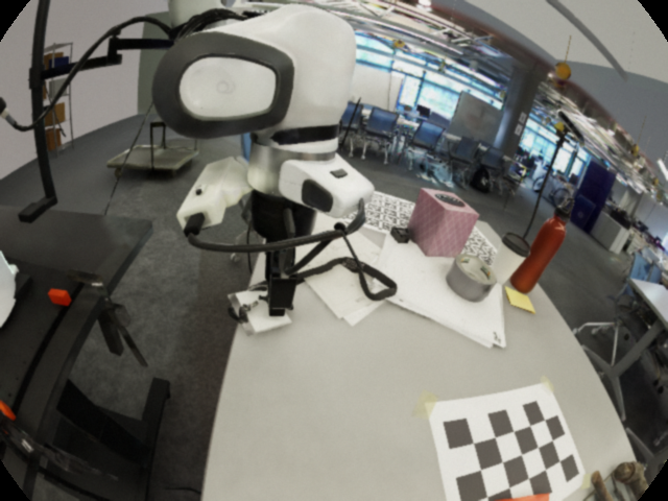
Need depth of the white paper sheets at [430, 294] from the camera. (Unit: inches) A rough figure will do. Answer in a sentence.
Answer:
In this image, the depth of the white paper sheets at [430, 294] is roughly 19 inches.
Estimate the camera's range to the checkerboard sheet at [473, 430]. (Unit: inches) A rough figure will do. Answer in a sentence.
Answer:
The range from the camera to the checkerboard sheet at [473, 430] is 11 inches.
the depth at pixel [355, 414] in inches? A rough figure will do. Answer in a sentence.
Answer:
The distance between the camera and pixel [355, 414] comes out to 11 inches.
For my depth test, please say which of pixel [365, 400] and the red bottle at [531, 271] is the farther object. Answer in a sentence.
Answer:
Depth comparison of pixel [365, 400] and the red bottle at [531, 271]: the farther is the red bottle at [531, 271].
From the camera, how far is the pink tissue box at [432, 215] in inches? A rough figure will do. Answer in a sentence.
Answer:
The pink tissue box at [432, 215] sits 23 inches from the camera.
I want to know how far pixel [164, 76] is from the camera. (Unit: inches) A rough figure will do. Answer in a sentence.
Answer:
In this image, the depth of pixel [164, 76] is roughly 5 inches.
